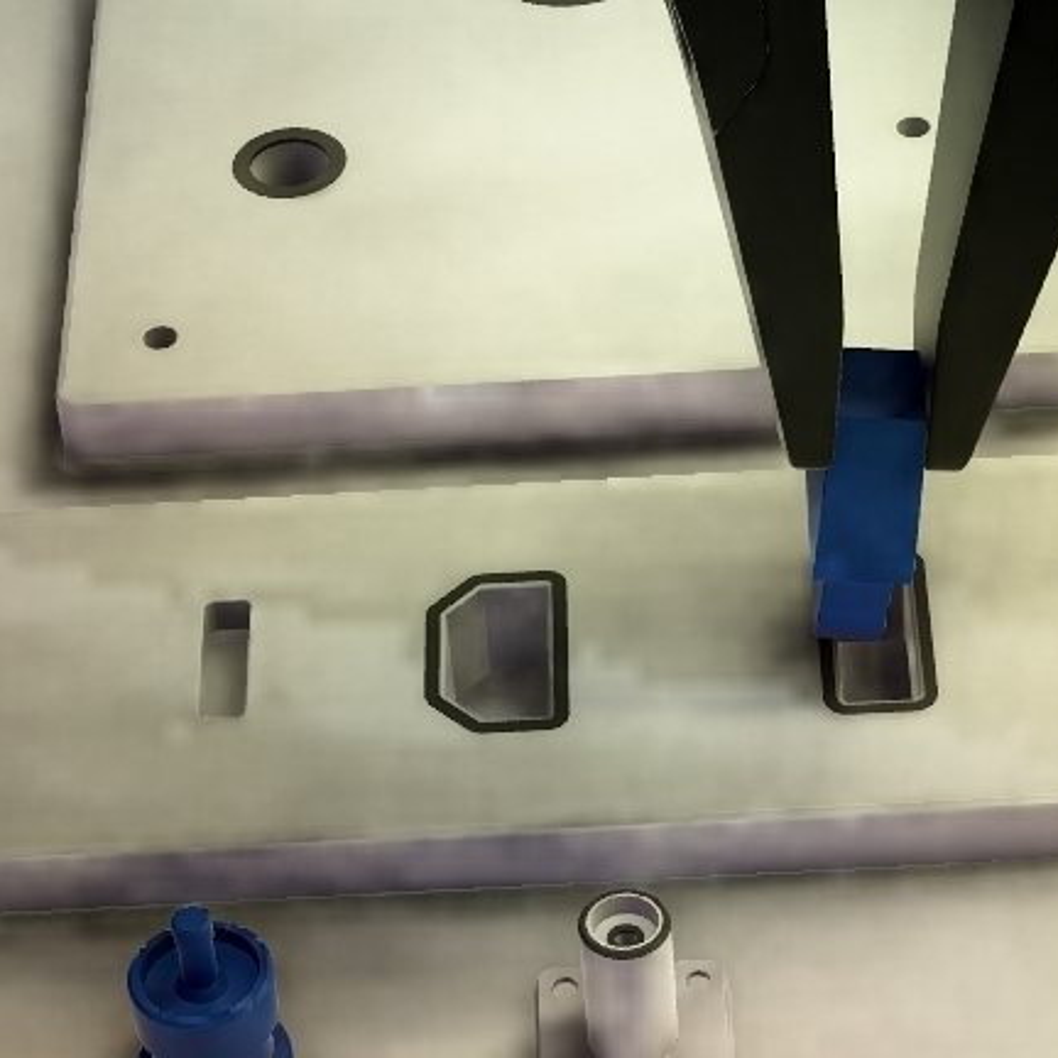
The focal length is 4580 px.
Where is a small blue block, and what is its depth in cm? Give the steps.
Pixel: (851, 508)
Edges: (855, 638), (871, 347)
Size in pixels = √((871 − 855)² + (638 − 347)²) = 291 px
Actual size ≈ 2.9 cm
Depth = focal length × actual size / size in pixels = 4580 × 2.9 / 291 = 45.6 cm
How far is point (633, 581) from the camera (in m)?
0.457
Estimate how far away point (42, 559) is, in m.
0.465
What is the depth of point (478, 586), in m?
0.458
